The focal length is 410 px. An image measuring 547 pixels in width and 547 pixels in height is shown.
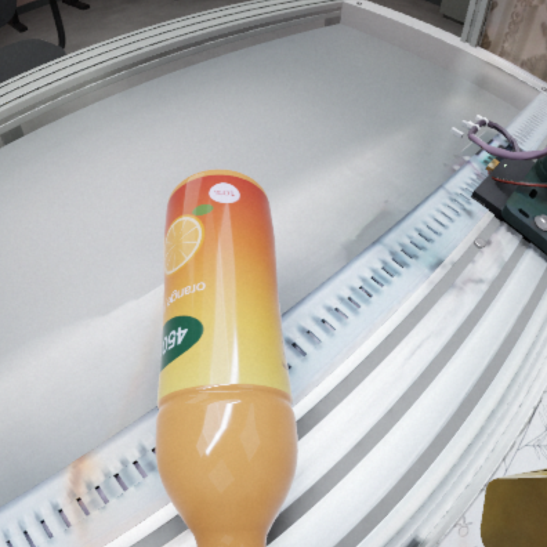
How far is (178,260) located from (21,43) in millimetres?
1608

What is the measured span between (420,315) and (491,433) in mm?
90

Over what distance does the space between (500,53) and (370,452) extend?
2.226ft

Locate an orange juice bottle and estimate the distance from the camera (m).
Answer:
(242,375), 0.152 m

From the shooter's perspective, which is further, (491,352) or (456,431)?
(491,352)

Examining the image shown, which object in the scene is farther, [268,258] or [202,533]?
[268,258]

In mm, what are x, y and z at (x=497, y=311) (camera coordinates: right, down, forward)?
(152, 27, 250)

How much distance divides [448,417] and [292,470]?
0.11m

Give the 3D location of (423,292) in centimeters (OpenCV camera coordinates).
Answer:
(9.7, 1.3, 25.6)

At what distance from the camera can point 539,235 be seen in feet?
0.90

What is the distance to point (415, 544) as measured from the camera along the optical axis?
0.18 metres

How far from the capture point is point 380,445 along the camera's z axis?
19.6cm

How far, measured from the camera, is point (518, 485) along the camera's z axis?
5.9cm

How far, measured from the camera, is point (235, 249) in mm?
188

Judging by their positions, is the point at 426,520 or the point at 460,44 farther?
the point at 460,44

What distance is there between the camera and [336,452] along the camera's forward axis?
193mm

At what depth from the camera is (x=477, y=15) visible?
0.52 m

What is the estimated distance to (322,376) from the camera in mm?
218
